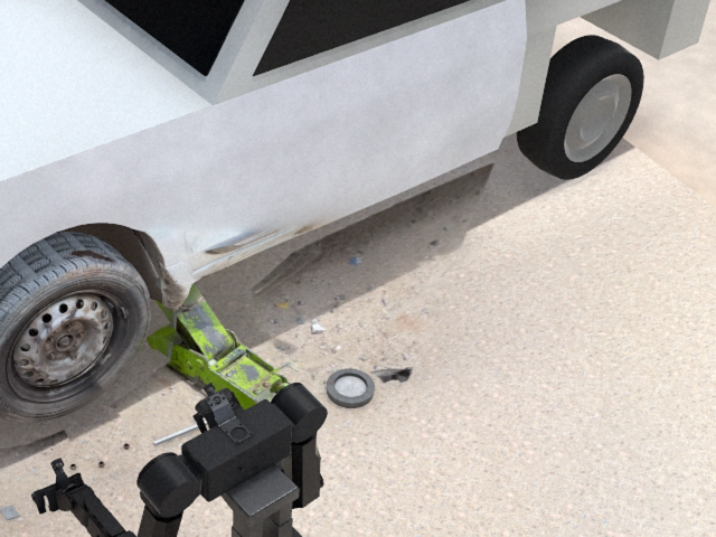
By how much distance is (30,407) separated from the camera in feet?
13.060

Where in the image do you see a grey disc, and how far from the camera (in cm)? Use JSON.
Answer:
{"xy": [352, 383], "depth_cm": 448.4}

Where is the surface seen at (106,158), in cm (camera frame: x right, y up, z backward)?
(-76.1, 33.4, -365.1)

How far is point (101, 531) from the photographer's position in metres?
3.184

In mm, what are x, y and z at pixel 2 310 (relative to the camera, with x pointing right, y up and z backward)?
(-1088, -129, -3692)

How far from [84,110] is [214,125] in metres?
0.408

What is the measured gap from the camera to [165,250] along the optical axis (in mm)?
3974

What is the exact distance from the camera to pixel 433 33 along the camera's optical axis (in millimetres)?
4370

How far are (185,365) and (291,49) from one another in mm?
1256

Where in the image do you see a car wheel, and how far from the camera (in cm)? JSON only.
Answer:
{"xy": [64, 276], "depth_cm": 375.9}

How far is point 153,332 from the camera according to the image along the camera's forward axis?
4.563m

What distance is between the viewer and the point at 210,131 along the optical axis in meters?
3.867

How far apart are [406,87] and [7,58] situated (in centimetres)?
139.0

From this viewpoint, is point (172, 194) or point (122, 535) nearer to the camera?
point (122, 535)

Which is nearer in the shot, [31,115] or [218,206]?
[31,115]

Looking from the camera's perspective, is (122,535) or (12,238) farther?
(12,238)

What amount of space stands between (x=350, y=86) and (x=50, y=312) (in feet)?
4.188

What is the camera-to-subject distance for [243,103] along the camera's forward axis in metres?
3.918

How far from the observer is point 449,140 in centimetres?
471.7
